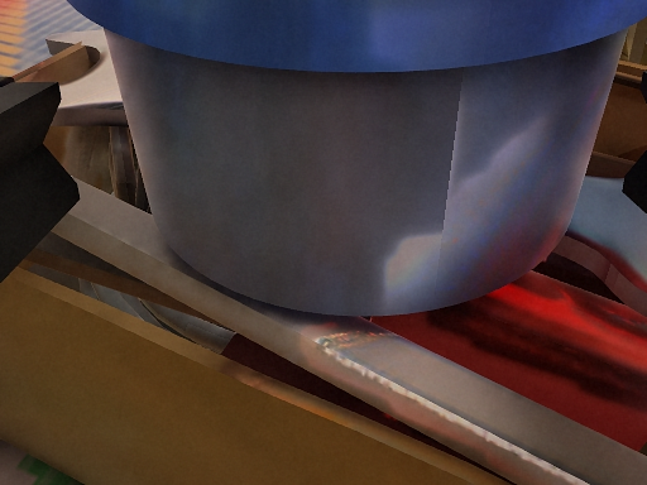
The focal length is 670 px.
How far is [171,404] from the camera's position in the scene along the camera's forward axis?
0.124 m

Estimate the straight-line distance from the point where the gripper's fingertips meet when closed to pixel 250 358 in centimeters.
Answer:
5.1

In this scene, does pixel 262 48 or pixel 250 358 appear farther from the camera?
pixel 250 358

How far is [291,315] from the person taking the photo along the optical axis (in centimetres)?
11.5

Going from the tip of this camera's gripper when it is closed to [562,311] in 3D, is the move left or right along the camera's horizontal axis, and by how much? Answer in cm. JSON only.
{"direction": "right", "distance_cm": 4.0}

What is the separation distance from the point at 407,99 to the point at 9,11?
451 mm

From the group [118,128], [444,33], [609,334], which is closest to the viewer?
[444,33]

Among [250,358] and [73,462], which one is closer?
[250,358]

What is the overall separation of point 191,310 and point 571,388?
74 mm

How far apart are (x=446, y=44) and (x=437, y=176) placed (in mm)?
22

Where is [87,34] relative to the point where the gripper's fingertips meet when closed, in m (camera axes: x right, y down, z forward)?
(-0.077, -0.039, 0.081)

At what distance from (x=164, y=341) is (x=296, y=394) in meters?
0.024

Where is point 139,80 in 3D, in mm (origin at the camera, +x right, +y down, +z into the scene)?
(-27, -24, 99)

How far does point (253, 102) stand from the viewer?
87mm

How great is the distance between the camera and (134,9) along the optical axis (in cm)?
8.1

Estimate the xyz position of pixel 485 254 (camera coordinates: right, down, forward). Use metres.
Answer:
(0.026, 0.002, 0.106)

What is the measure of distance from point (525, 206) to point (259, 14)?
0.171ft

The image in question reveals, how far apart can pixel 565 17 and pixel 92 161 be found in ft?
0.565

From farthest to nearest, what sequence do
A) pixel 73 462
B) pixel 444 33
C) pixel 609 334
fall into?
pixel 73 462, pixel 609 334, pixel 444 33

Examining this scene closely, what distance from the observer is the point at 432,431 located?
0.102 meters

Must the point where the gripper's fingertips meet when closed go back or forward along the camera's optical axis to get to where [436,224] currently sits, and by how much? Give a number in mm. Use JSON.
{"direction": "back", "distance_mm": 29}

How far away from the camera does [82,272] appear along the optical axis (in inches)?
5.42

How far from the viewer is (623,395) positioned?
0.390 feet

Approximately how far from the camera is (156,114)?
100 mm

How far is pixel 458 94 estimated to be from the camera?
8.4cm

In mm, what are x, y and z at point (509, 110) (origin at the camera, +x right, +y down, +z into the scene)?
(25, -17, 89)

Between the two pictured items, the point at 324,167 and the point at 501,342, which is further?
the point at 501,342
